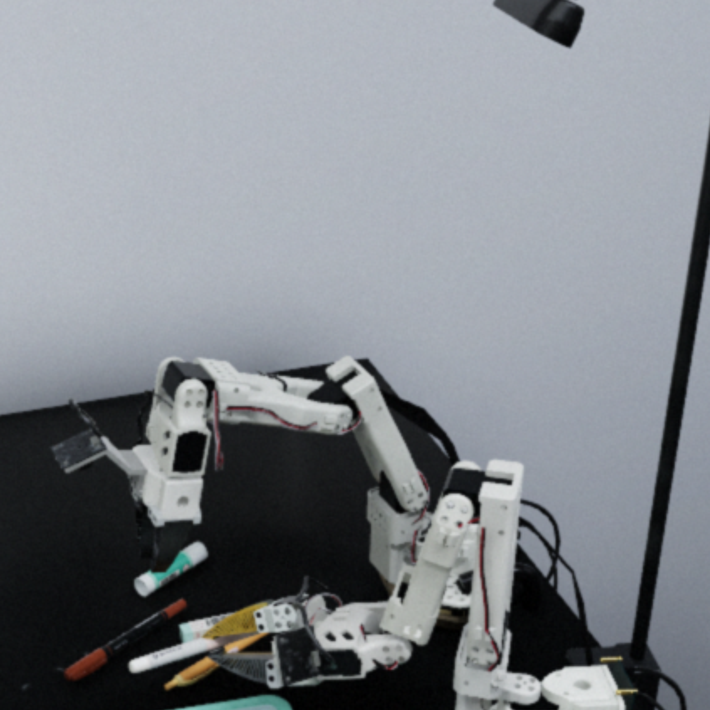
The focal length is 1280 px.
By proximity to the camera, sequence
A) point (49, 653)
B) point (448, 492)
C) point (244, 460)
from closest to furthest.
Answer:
point (448, 492) < point (49, 653) < point (244, 460)

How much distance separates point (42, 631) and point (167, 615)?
115mm

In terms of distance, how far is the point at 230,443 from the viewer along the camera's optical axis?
4.754 ft

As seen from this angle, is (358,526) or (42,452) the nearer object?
(358,526)

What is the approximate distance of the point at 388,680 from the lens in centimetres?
108.5

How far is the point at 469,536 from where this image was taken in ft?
3.765

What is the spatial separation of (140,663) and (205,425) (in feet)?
0.637

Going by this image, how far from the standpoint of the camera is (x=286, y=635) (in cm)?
89.7

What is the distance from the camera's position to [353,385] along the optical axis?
3.380 ft

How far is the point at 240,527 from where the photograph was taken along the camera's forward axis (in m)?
1.294

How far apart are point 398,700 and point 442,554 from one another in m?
0.238

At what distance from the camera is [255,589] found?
1199 mm

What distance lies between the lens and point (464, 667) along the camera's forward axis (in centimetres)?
92.5

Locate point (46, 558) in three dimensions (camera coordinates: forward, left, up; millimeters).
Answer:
(1241, 307, -202)

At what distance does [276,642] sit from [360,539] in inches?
15.34

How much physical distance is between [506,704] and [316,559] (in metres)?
0.335

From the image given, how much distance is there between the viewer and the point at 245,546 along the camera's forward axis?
1.265 meters

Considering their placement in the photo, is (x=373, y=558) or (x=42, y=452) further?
(x=42, y=452)

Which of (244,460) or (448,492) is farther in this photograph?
(244,460)

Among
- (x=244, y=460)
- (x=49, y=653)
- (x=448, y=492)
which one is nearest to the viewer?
(x=448, y=492)

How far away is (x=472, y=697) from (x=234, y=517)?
0.432 metres

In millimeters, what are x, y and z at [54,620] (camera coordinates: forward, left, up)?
(1152, 278, -246)

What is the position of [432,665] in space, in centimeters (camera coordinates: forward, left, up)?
(110.4, -6.8, -27.1)
